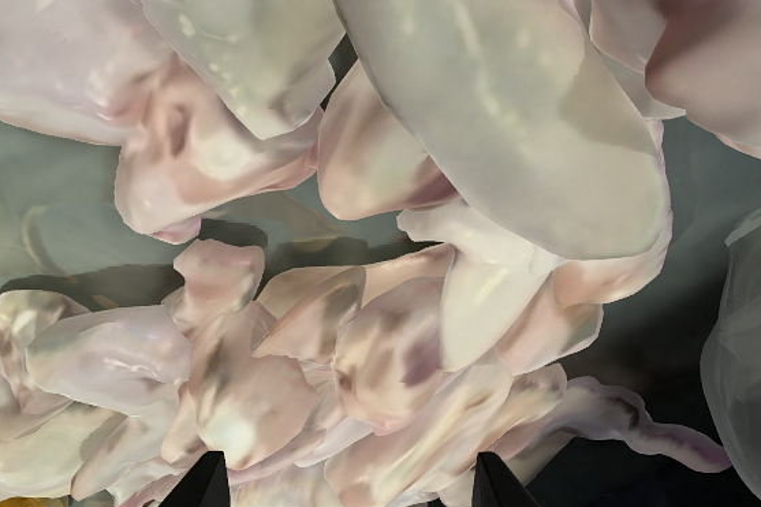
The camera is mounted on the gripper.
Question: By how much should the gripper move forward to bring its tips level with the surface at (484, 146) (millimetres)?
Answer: 33 mm

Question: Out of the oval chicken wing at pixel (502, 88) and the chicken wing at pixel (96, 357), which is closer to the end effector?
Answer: the oval chicken wing

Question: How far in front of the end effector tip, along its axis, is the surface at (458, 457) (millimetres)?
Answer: 146 mm

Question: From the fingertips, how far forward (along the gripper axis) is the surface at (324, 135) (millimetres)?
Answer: 82 mm

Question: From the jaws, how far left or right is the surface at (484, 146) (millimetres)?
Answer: right: 24 mm

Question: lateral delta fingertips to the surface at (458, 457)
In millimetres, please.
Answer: right: 47 mm

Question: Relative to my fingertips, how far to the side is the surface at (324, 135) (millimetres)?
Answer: left: 7 mm

